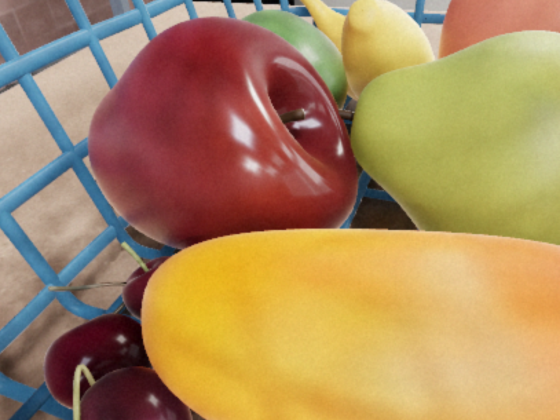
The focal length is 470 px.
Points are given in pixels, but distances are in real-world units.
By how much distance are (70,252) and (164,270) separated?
9.1 cm

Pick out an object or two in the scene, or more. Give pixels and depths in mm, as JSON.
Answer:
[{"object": "dark red fruit", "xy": [183, 137], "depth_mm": 114}, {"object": "green pear", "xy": [531, 124], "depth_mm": 107}]

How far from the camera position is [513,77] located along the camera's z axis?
0.113m

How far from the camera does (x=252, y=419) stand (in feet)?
0.257

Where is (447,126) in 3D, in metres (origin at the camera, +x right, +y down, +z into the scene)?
(0.043, -0.021, 0.119)

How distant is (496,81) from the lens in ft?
0.377

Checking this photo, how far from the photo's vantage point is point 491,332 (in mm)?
66

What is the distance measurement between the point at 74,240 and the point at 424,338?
0.513ft

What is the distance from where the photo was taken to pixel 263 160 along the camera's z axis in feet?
0.369

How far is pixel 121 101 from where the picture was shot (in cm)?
12.8

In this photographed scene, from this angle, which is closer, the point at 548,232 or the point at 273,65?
the point at 548,232

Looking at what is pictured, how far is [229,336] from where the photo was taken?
0.265 ft

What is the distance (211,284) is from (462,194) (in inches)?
2.65

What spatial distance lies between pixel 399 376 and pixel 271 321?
23 mm

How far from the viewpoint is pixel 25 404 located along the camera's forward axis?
0.395 feet

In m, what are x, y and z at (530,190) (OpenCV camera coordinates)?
(0.059, -0.004, 0.108)
